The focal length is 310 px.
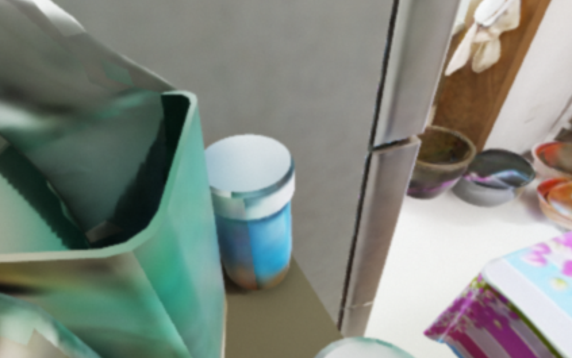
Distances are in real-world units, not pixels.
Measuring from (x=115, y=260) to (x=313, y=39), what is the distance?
0.761ft

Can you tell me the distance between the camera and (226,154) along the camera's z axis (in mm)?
185

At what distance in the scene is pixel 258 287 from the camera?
21.7 cm

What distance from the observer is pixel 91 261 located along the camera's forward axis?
0.067 metres

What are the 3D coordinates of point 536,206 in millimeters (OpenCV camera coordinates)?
(1247, 143, 1829)

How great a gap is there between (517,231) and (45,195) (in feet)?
6.518

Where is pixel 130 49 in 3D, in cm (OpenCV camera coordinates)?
(-10.6, -8.8, 20.0)

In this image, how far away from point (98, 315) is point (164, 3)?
0.622 feet

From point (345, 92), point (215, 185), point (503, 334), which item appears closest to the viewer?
point (215, 185)

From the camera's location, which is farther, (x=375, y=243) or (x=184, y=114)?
(x=375, y=243)

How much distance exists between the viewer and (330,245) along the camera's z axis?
43.4 cm

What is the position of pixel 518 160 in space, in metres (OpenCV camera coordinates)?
(1.174, -0.094, 1.849)

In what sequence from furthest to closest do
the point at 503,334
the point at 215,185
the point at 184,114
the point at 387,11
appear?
the point at 503,334 → the point at 387,11 → the point at 215,185 → the point at 184,114

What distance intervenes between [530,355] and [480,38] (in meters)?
1.347

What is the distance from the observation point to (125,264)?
0.070 m

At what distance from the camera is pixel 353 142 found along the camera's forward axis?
1.105 feet

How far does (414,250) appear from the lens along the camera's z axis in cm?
160.6

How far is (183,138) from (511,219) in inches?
79.31

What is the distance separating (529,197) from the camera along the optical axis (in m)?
1.876

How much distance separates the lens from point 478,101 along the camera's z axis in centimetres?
174.2

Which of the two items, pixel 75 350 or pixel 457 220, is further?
pixel 457 220

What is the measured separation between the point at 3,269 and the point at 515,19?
1.836 metres
